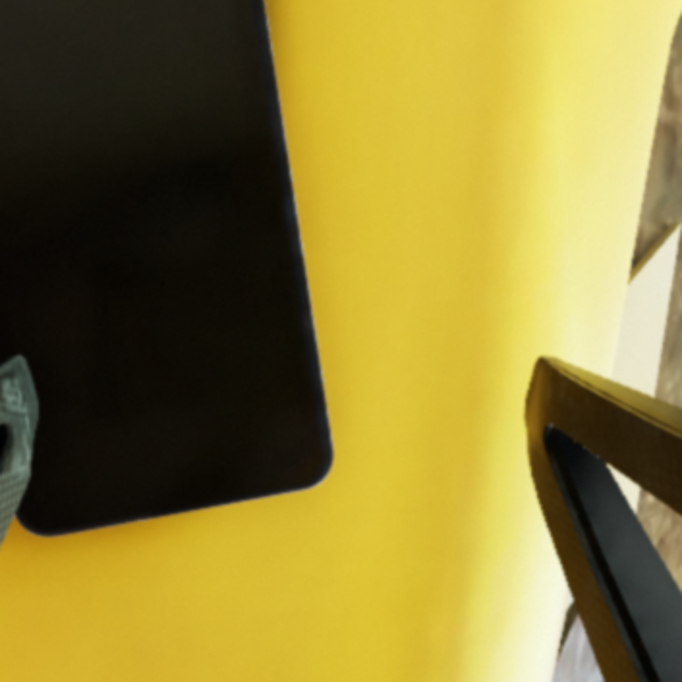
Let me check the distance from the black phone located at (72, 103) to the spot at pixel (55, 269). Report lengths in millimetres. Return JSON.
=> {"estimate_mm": 37}
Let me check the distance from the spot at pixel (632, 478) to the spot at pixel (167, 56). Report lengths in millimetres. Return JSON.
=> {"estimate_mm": 111}
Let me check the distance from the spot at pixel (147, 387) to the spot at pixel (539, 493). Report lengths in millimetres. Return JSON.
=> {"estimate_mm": 84}
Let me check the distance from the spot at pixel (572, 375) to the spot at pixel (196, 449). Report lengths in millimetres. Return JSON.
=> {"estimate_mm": 84}
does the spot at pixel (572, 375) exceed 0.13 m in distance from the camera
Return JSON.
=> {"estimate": false}
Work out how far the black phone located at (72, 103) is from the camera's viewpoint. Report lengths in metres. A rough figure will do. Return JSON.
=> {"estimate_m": 0.09}
